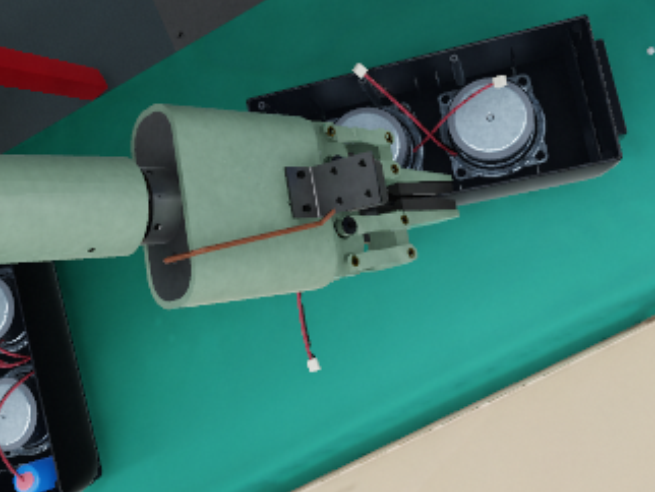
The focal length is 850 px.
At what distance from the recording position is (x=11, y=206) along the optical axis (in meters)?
0.33

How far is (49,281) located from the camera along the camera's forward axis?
66.0 centimetres

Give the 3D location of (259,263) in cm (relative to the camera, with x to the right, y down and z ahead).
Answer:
(-3.4, 0.8, 41.3)

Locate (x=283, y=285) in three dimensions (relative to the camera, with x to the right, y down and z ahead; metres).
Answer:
(-0.023, 0.019, 0.430)

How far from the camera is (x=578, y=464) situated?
1.849ft

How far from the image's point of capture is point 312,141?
17.86 inches

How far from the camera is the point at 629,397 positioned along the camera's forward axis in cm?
55.9

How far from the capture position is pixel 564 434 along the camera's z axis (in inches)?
22.31

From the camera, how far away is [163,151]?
0.40 m

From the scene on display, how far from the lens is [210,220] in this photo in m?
0.40

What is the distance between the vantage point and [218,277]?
0.40m

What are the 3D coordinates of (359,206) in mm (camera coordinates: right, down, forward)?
(15, -21, 432)
